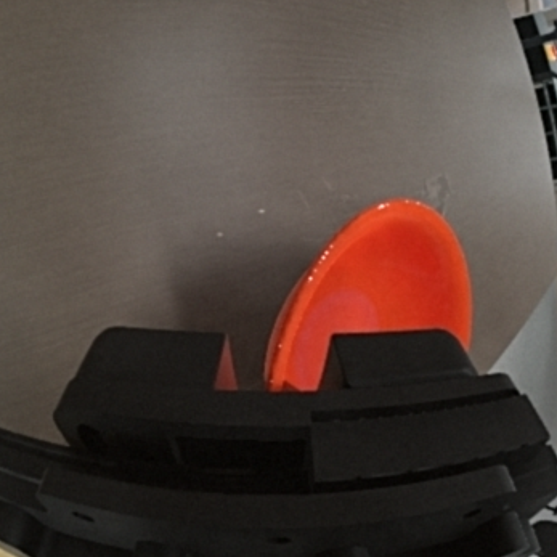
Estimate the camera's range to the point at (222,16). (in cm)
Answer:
20.1 cm
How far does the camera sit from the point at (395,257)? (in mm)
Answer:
222 mm
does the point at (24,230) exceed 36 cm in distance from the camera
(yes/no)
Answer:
no
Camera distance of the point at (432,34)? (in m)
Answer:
0.342 m
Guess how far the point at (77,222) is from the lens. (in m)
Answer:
0.170 m
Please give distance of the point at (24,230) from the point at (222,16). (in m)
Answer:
0.182 m
